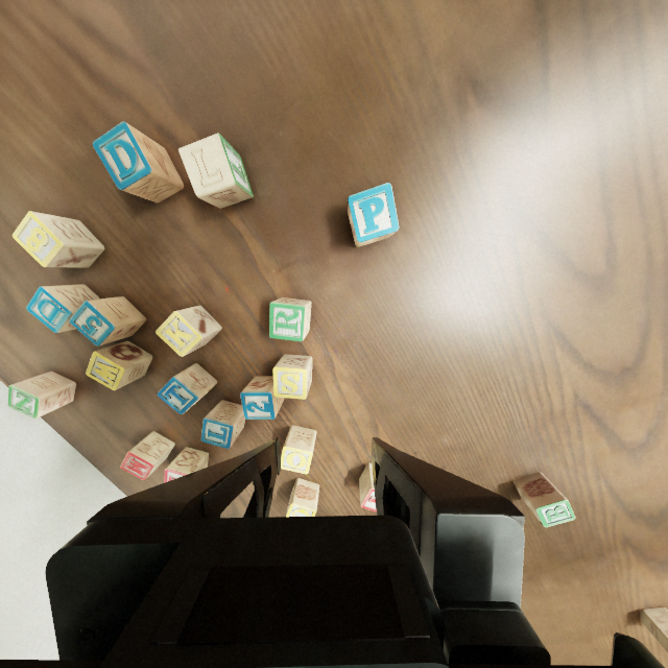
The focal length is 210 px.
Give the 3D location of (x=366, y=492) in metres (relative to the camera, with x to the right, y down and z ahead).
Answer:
(0.034, 0.164, 0.218)

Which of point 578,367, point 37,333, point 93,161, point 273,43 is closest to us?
point 273,43

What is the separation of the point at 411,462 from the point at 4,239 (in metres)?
0.38

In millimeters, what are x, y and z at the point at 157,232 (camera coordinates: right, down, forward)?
(-155, -89, 183)

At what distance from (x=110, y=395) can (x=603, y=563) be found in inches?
25.05

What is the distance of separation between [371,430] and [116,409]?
29.4cm

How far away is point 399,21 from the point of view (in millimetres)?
136

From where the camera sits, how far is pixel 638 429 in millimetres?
209

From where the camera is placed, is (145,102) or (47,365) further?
(47,365)

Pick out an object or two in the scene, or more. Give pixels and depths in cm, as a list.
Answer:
- letter block (295, 324): 16.8 cm

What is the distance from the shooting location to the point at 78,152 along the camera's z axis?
0.556 feet

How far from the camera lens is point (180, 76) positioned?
5.96 inches

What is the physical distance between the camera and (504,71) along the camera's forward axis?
0.14 meters

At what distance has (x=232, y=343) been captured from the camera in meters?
0.21

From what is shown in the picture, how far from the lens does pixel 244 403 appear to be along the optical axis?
0.19 m

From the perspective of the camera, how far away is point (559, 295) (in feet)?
0.58

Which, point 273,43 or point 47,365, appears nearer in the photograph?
point 273,43

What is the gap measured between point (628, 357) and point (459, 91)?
0.26 m
